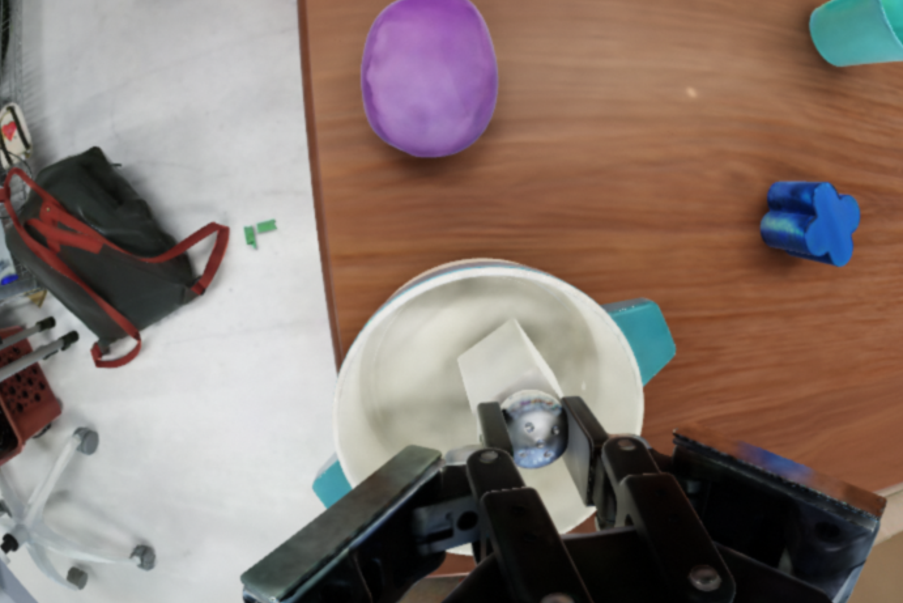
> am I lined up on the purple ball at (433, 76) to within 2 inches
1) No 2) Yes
1)
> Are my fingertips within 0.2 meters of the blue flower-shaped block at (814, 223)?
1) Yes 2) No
1)
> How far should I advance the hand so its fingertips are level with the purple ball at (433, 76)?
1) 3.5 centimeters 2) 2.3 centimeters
2)
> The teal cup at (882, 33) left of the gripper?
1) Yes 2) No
2)
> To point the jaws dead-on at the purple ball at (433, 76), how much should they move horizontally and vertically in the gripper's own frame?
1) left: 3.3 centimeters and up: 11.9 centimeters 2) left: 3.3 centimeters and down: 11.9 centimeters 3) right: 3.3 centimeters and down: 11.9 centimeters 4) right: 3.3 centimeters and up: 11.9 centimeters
1)
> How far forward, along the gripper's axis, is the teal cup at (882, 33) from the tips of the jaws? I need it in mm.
20 millimeters
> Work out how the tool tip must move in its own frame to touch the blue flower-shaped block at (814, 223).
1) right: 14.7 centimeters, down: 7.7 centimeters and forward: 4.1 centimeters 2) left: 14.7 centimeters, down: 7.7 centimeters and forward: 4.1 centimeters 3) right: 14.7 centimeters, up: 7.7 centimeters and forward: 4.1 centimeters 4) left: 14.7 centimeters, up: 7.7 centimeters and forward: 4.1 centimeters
3)
